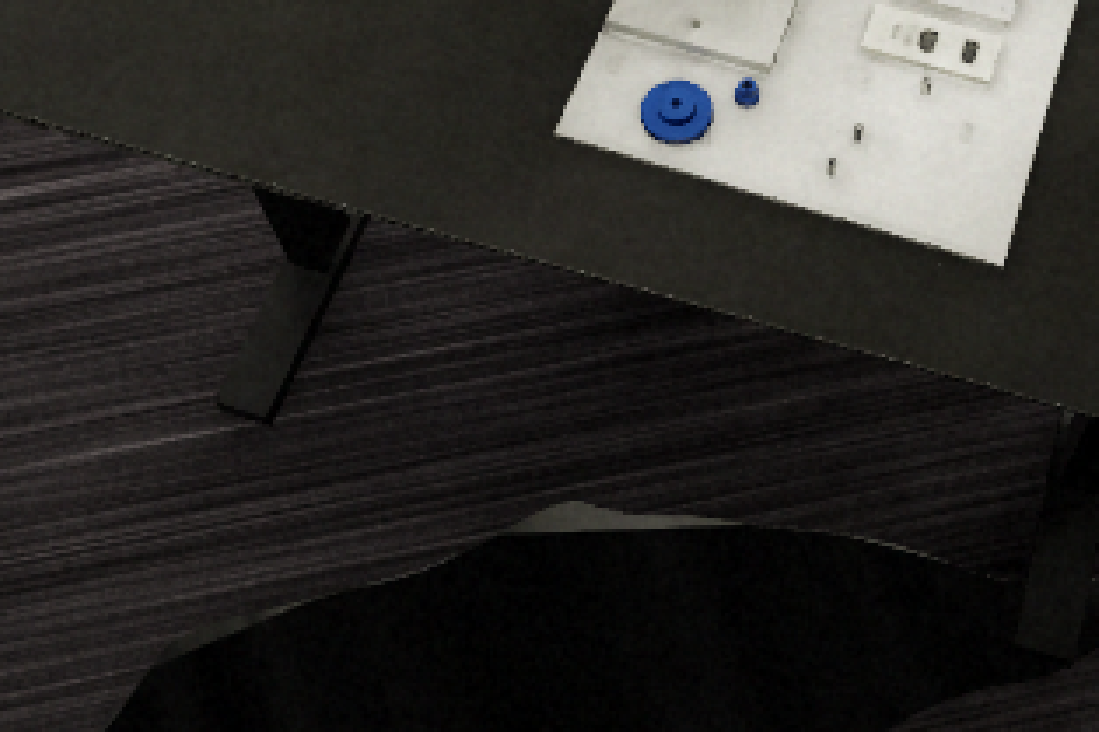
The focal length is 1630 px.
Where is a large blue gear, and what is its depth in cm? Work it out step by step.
Location: (680, 120)
Opposite edges: (641, 110), (713, 110)
Span in the image = 713 − 641 = 72 px
Real span ≈ 6.0 cm
Depth = focal length × real span / span in the image = 1630 × 6.0 / 72 = 135.8 cm
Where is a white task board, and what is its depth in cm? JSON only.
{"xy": [855, 64], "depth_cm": 139.4}
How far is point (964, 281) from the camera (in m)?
1.295
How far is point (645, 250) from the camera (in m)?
1.309
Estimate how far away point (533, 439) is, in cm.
200.7
